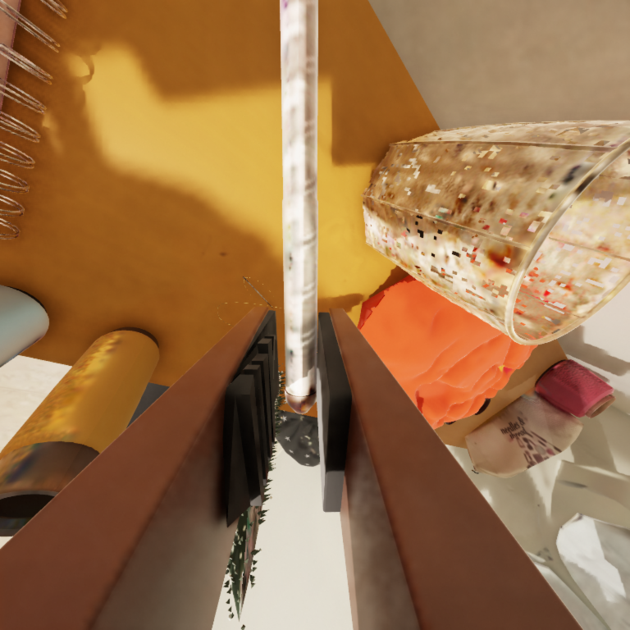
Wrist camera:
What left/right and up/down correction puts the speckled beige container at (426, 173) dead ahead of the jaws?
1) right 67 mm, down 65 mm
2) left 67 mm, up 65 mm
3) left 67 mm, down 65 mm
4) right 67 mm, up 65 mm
4
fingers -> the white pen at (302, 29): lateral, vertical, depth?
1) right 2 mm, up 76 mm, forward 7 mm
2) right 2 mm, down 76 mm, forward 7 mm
1
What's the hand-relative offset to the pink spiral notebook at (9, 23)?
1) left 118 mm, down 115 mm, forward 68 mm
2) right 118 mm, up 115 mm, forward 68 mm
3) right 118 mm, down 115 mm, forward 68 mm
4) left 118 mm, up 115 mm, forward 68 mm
4
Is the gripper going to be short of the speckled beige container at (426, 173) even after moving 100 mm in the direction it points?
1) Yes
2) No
2
